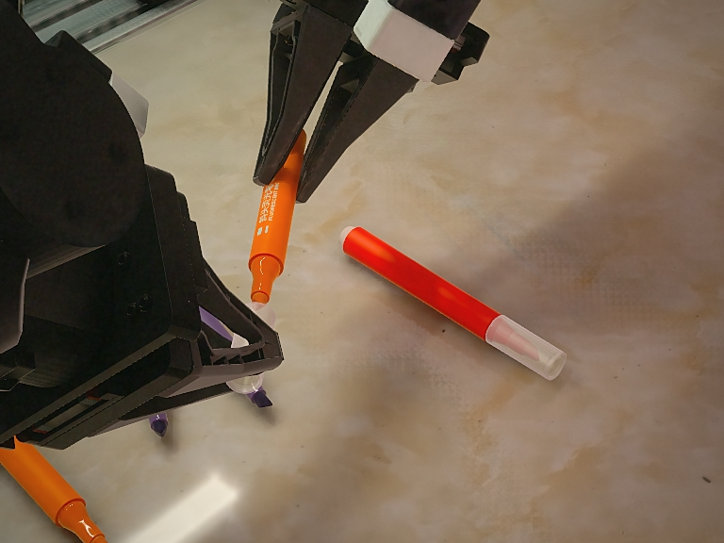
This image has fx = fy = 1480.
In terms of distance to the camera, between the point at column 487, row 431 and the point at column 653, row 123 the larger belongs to the point at column 653, row 123.
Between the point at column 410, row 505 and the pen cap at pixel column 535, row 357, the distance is 99 millimeters.
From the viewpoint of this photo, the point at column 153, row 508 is 622 millimeters away.
